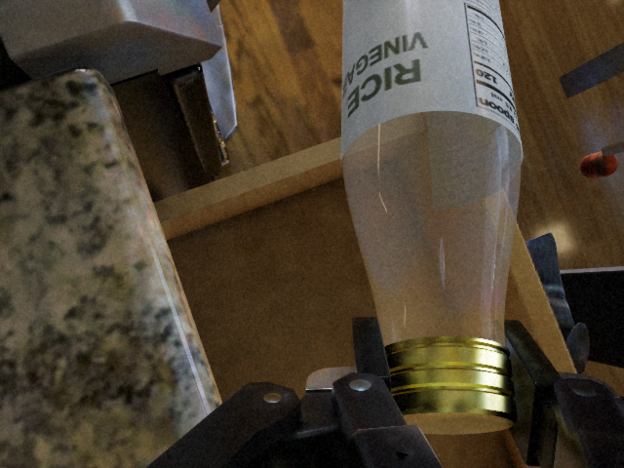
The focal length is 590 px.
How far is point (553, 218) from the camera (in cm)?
121.0
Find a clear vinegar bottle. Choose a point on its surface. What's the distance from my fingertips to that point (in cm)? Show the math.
Where the fingertips would meet: at (433, 350), depth: about 16.9 cm
Clear vinegar bottle: at (455, 123), depth: about 15.7 cm
Ahead = object depth - fingertip depth = 15.7 - 16.9 = -1.2 cm
Right of the fingertips: about 0.4 cm
Down from the fingertips: about -6.3 cm
Distance = sqrt(ahead^2 + right^2 + down^2) = sqrt((-1.2)^2 + 0.4^2 + (-6.3)^2) = 6.4 cm
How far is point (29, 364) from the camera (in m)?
0.237
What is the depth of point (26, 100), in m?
0.246
